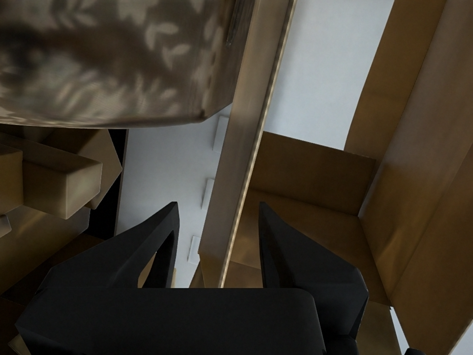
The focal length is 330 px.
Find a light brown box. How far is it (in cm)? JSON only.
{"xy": [56, 180], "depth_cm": 45.4}
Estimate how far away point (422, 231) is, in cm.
31.3
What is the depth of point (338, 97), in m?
0.717
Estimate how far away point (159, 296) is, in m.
0.081
